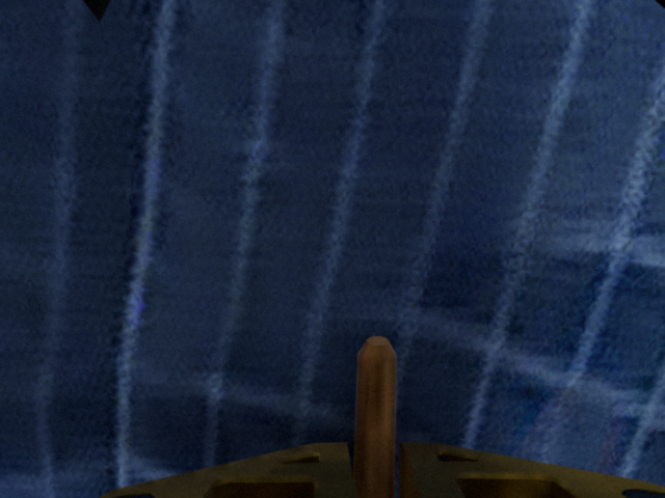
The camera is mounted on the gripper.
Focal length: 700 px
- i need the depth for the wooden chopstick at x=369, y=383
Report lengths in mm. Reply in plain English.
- It's about 88 mm away.
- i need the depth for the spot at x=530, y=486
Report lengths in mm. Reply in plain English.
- It's about 75 mm away.
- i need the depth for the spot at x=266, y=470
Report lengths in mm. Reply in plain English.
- It's about 78 mm away.
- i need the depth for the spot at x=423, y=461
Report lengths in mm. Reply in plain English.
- It's about 82 mm away.
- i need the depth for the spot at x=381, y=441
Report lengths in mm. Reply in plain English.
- It's about 90 mm away.
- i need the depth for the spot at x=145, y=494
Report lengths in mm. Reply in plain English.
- It's about 69 mm away.
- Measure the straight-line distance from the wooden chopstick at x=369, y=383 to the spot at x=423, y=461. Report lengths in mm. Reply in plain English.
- Straight line: 12 mm.
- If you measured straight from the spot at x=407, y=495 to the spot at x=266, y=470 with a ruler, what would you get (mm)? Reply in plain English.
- 19 mm
